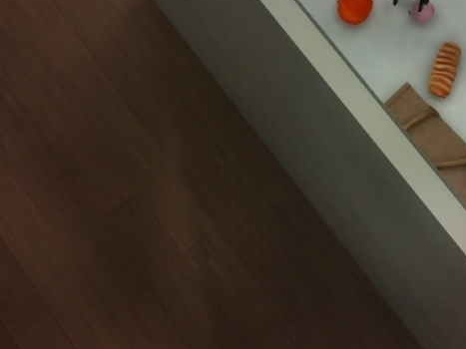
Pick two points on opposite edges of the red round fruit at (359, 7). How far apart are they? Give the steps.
Actual size ≈ 9.2 cm
Endpoints: (337, 7), (372, 7)
Size in the image = 372 − 337 = 35 px
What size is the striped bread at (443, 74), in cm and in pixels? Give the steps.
Actual size ≈ 14.7 cm
Endpoints: (437, 96), (452, 43)
Size in the image = √((452 − 437)² + (96 − 43)²) = 55 px
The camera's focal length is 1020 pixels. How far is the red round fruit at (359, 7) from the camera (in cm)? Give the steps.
Distance from the camera = focal length × actual size ÷ size in the image = 1020 × 9.2 ÷ 35 = 268.1 cm
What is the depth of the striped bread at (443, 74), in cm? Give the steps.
Distance from the camera = focal length × actual size ÷ size in the image = 1020 × 14.7 ÷ 55 = 272.6 cm
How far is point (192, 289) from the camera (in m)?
3.300
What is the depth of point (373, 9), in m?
2.699
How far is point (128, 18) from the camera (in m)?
3.558
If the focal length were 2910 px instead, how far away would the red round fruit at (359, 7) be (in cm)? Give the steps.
Distance from the camera = focal length × actual size ÷ size in the image = 2910 × 9.2 ÷ 35 = 764.9 cm
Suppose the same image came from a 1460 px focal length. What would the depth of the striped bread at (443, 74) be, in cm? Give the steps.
Distance from the camera = focal length × actual size ÷ size in the image = 1460 × 14.7 ÷ 55 = 390.2 cm
